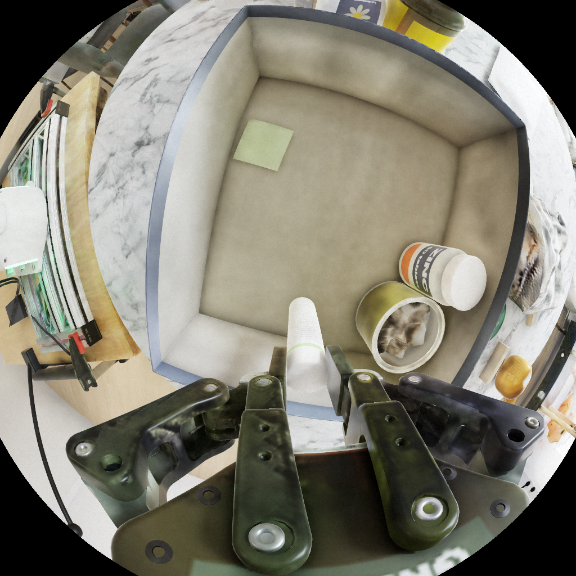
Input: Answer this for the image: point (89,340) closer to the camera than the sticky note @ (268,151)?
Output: Nope
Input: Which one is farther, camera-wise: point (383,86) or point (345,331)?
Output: Point (345,331) is further away.
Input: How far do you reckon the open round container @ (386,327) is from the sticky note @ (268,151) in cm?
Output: 21.8 cm
